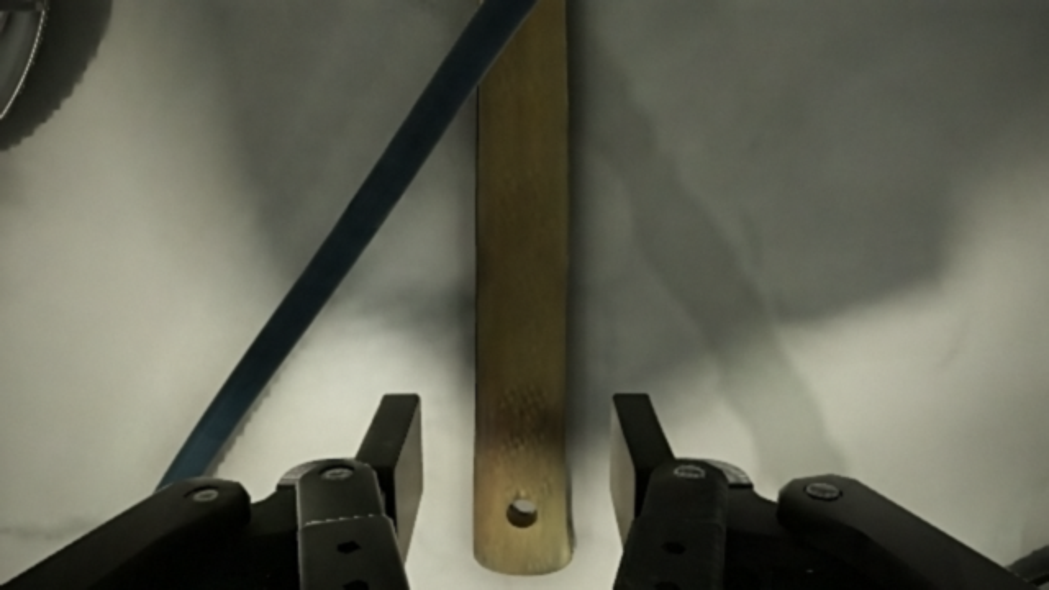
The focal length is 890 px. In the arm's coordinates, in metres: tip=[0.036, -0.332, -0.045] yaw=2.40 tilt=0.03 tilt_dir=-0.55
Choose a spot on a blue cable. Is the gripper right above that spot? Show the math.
Blue cable: at (299, 317)
Spot straight below the gripper: (522, 363)
Error right in the picture ≈ -0.047 m
Error up in the picture ≈ 0.022 m
Picture right, in the arm's axes = (cos(yaw), sin(yaw)) = (cos(2.40), sin(2.40)) = (-0.737, 0.675)
Picture up, in the arm's axes = (-sin(yaw), cos(yaw)) = (-0.675, -0.737)
Move = error right × picture right + error up × picture up = -0.047 × (-0.737, 0.675) + 0.022 × (-0.675, -0.737) = (0.020, -0.048) m
Target = tip + move = (0.036, -0.332) + (0.020, -0.048) = (0.056, -0.380) m
Length of the move = √(0.020² + (-0.048)²) = 0.052 m
Lined up (within 0.02 m)? 0.052 ≥ 0.02, so no
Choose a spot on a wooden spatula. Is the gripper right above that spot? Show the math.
Wooden spatula: at (538, 174)
Spot straight below the gripper: (522, 363)
Error right in the picture ≈ 0.004 m
Error up in the picture ≈ 0.048 m
Picture right, in the arm's axes = (cos(yaw), sin(yaw)) = (cos(2.40), sin(2.40)) = (-0.737, 0.675)
Picture up, in the arm's axes = (-sin(yaw), cos(yaw)) = (-0.675, -0.737)
Move = error right × picture right + error up × picture up = 0.004 × (-0.737, 0.675) + 0.048 × (-0.675, -0.737) = (-0.035, -0.033) m
Target = tip + move = (0.036, -0.332) + (-0.035, -0.033) = (0.001, -0.365) m
Length of the move = √((-0.035)² + (-0.033)²) = 0.048 m
Lined up (within 0.02 m)? 0.048 ≥ 0.02, so no
